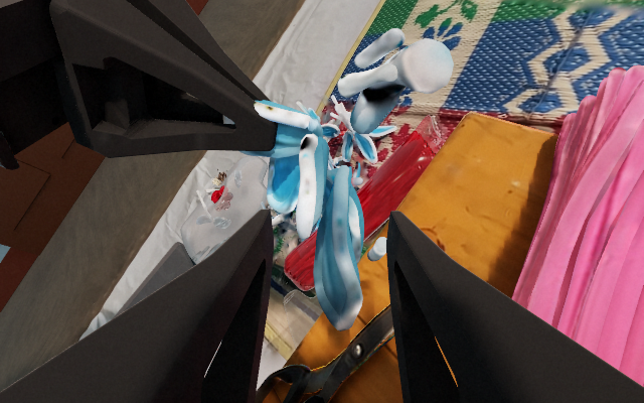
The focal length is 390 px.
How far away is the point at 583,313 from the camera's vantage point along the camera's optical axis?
11.7 centimetres

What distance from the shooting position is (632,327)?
0.110m

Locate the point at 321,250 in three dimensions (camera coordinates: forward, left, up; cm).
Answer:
(14.8, 0.0, -1.9)

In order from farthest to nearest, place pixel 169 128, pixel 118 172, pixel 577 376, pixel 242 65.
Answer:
1. pixel 118 172
2. pixel 242 65
3. pixel 169 128
4. pixel 577 376

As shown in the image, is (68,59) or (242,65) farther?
(242,65)

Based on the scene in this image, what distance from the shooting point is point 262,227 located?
0.099m

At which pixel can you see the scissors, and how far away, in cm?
(343, 370), 21.5 cm

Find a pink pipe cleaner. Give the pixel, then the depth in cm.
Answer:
(617, 140), 12.9 cm

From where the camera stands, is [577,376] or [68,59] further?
[68,59]

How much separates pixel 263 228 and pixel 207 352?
4.2cm

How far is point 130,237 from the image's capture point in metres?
1.244

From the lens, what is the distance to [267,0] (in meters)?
1.351

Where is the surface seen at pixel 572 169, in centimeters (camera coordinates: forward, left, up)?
(15.1, -9.7, 1.2)

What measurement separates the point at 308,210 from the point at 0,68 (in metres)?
0.103

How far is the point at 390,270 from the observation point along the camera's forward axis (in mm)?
110

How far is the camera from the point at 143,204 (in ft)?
4.246

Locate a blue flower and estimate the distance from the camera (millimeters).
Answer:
(302,186), 113 millimeters

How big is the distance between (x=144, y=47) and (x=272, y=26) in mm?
1199

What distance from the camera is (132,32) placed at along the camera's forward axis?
0.129 m

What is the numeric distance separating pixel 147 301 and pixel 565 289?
128mm
